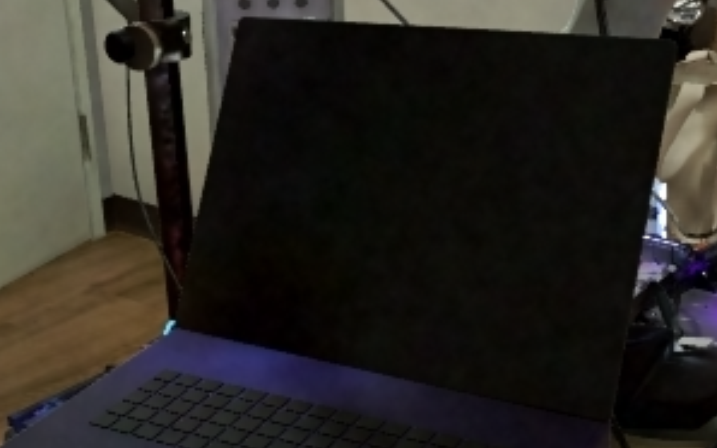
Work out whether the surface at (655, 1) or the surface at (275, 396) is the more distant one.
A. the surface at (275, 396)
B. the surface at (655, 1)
B
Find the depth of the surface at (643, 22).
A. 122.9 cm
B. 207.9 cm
A
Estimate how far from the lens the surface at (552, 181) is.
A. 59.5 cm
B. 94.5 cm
B
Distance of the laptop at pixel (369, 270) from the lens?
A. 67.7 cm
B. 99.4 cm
B
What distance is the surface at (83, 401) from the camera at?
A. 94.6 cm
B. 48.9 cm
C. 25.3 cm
A
